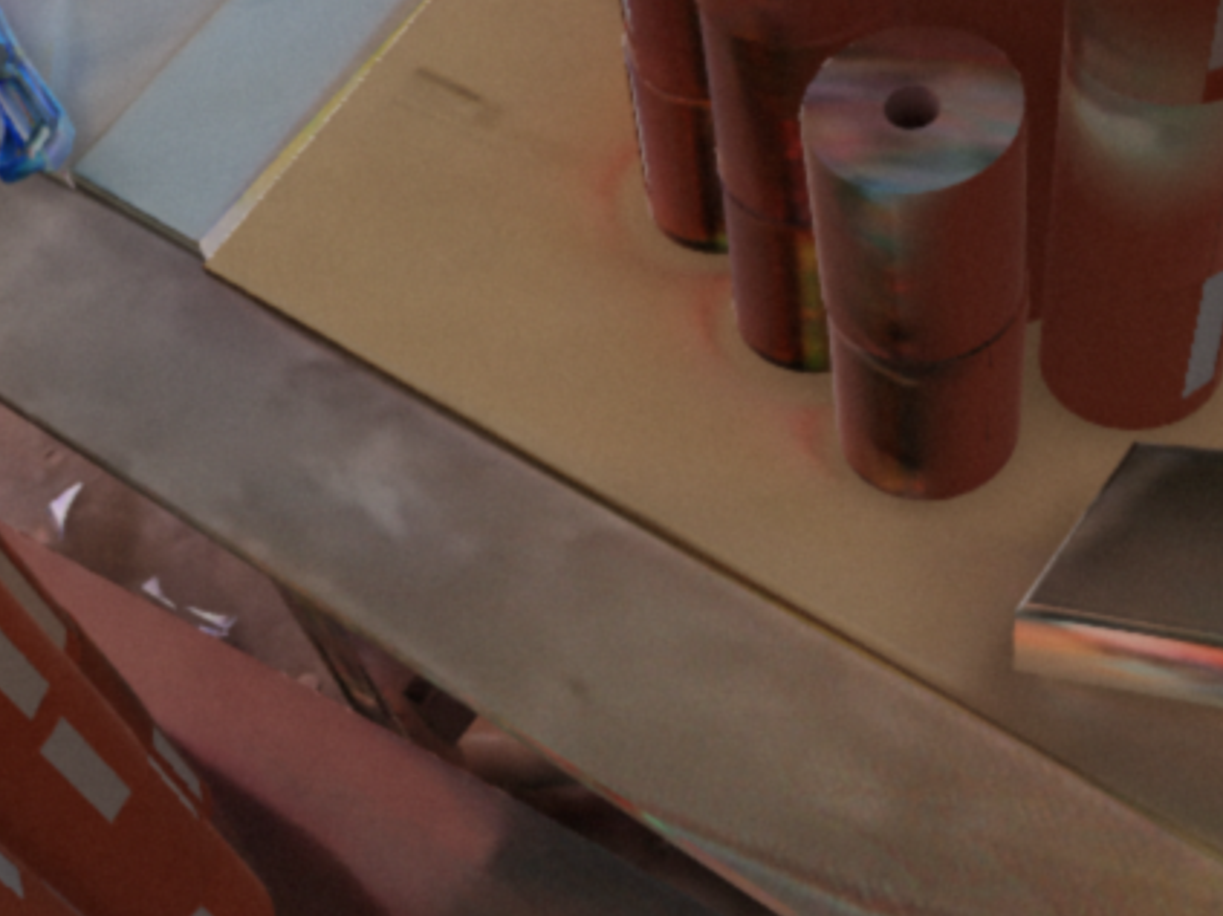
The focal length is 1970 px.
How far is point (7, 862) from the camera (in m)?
0.884
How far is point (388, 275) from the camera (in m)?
0.961
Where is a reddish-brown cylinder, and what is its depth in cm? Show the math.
Pixel: (900, 143)
Edges: (913, 26), (913, 360)
Apparent size = 360 − 26 = 334 px
Physical size ≈ 12.3 cm
Depth = focal length × physical size / apparent size = 1970 × 12.3 / 334 = 72.5 cm
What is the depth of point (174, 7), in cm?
107.9
